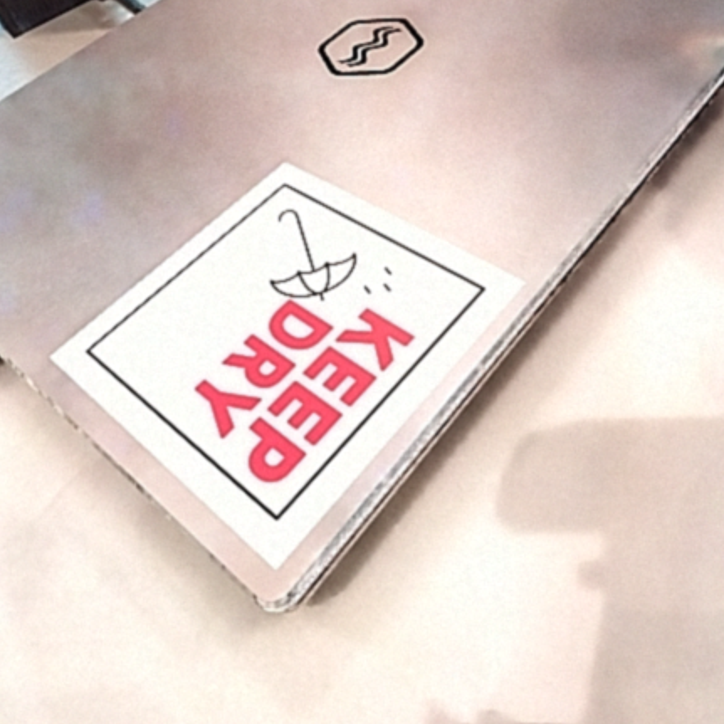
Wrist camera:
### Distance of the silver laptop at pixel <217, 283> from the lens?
0.173 m

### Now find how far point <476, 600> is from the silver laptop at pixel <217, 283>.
0.106 m

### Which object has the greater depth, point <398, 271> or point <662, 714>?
point <398, 271>

